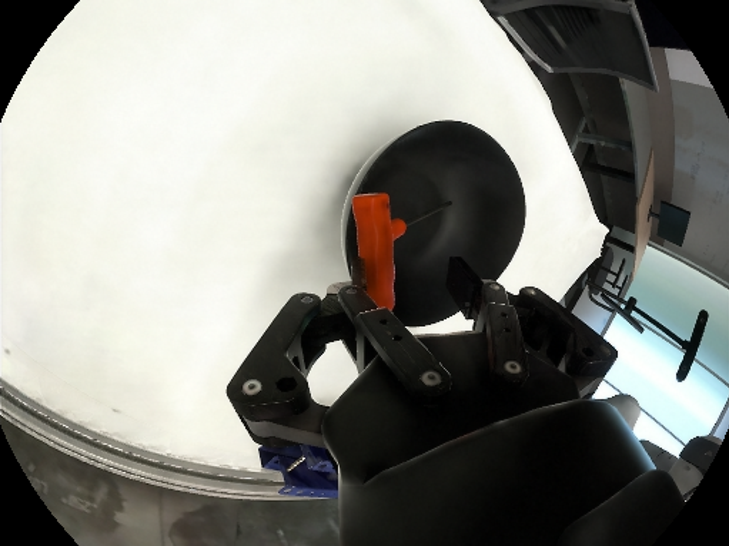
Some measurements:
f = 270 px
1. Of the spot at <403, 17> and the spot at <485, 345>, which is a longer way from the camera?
The spot at <403, 17>.
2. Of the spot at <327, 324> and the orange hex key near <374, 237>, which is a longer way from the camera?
The orange hex key near <374, 237>.
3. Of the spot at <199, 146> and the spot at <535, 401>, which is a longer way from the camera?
The spot at <199, 146>.
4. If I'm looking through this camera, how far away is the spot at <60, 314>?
About 13.9 cm.
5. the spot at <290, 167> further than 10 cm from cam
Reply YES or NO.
YES.
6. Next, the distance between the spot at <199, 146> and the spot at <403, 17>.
About 20.7 cm.
